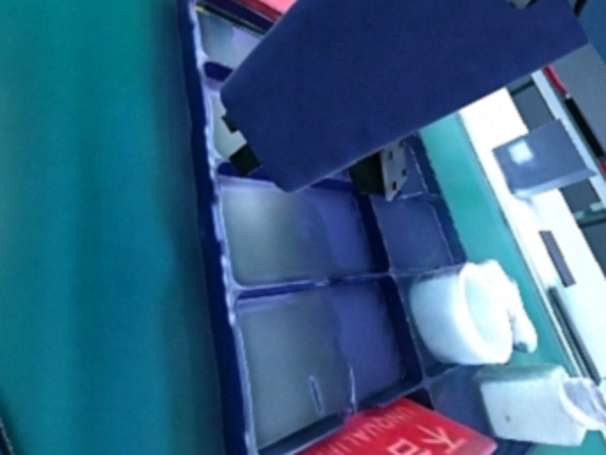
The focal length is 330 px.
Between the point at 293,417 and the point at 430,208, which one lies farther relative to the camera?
the point at 430,208

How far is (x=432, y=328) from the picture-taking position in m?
0.345

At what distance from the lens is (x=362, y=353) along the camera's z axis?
29.4 centimetres

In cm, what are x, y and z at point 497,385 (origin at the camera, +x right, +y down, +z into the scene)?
(19.0, 15.2, 37.2)

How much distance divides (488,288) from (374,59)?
1.218 ft

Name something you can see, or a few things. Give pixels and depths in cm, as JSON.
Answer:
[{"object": "white bottle", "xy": [525, 388], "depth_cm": 35.5}, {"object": "white tape roll", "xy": [460, 316], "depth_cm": 32.6}]

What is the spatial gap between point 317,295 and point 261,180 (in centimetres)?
10.6

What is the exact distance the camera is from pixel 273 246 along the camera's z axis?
0.264 meters

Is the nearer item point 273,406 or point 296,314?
point 273,406

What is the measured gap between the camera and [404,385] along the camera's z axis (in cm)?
30.5

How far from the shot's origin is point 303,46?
0.081 metres

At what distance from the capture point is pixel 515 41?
62 millimetres

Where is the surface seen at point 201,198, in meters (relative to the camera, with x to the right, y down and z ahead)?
(-0.076, -0.024, 0.229)

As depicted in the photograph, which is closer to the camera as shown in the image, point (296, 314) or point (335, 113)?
point (335, 113)

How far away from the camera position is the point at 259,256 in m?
0.252

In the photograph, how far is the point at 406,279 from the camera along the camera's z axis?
37.6 cm

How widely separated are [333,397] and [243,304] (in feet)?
0.325

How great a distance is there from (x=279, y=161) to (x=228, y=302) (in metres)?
0.124
